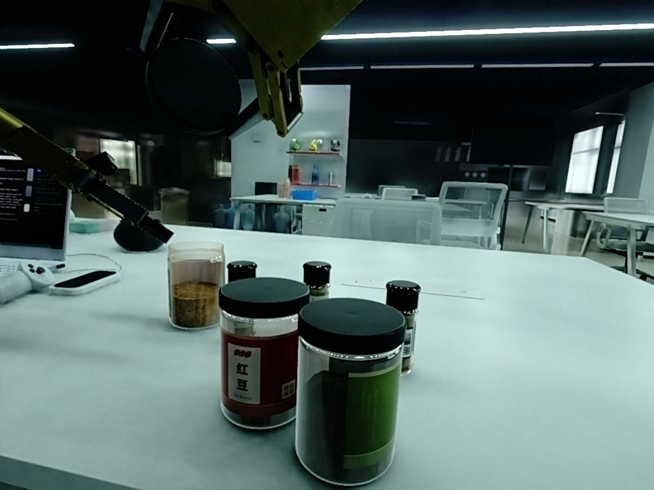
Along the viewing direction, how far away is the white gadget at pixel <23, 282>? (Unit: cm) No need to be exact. 64
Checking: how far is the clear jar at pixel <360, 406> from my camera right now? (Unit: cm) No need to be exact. 26
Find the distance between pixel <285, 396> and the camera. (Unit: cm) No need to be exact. 33
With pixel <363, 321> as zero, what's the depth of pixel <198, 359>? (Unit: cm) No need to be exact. 18
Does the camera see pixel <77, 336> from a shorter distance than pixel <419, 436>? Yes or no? no
